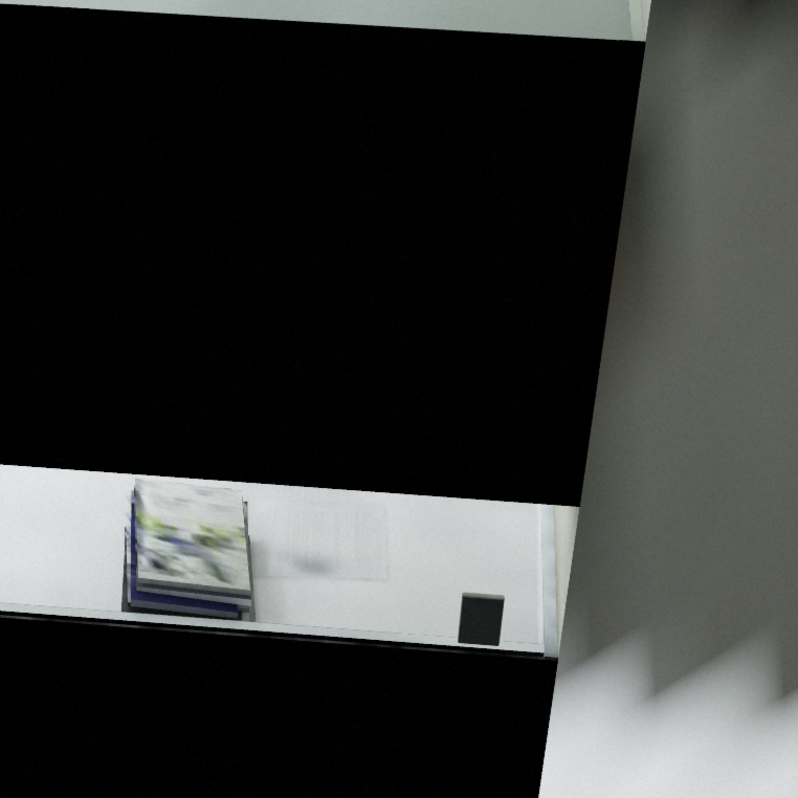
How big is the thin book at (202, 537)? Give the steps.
True span ~ 20.9 cm
Edges: (137, 530), (245, 542)
Span in the image = sqrt((245 - 137)**2 + (542 - 530)**2) = 109 px
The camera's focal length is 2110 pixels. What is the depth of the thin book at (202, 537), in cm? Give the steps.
Distance from the camera = focal length * true span / span in the image = 2110 * 20.9 / 109 = 404.6 cm
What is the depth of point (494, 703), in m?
3.903
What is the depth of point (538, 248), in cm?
329.0
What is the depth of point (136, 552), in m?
3.984
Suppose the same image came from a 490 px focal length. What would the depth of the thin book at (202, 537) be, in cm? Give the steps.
Distance from the camera = focal length * true span / span in the image = 490 * 20.9 / 109 = 94.0 cm
